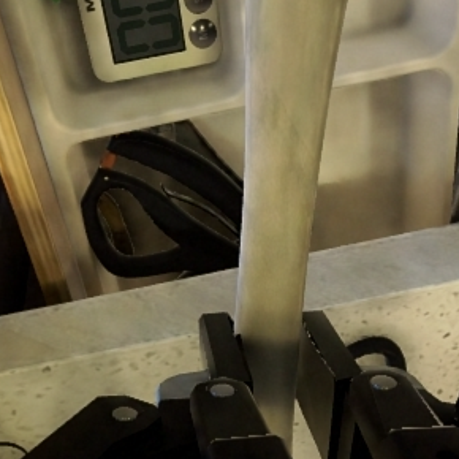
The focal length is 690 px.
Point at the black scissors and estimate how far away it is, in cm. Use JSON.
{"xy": [182, 230], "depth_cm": 35.5}
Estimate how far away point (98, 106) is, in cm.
32.6
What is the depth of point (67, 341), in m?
0.26
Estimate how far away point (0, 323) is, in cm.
27.7
